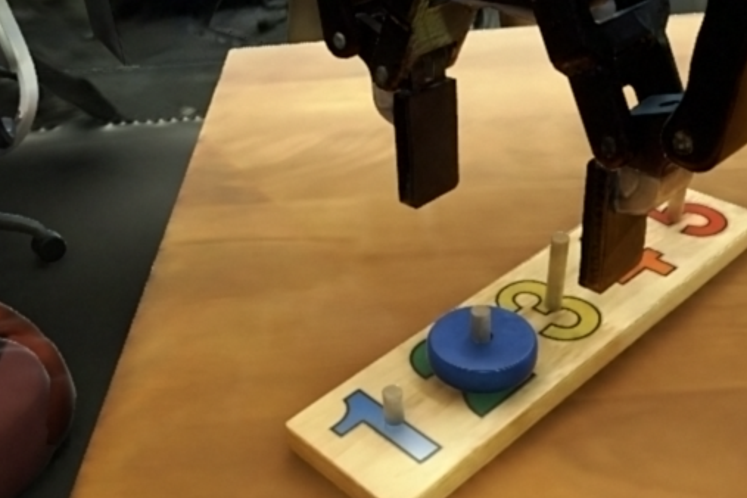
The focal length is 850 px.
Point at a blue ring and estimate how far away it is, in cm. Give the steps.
Pixel: (444, 342)
Opposite edges: (425, 349), (539, 349)
Span in pixels = 539 - 425 = 114 px
Real span ≈ 3.8 cm
Depth = focal length · real span / span in pixels = 850 · 3.8 / 114 = 28.3 cm
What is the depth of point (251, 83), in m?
0.551
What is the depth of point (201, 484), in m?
0.275
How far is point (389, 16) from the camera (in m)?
0.233
